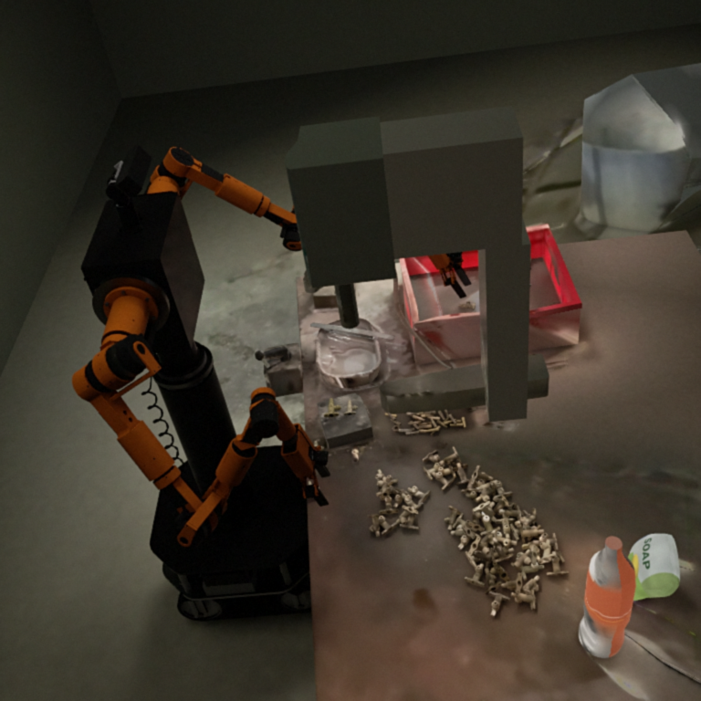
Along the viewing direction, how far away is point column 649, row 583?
Approx. 1.69m
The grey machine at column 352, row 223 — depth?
Approx. 1.74m
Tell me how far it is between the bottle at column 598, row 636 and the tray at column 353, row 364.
Approx. 1.02m
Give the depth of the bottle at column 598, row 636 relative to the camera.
Approx. 1.62m
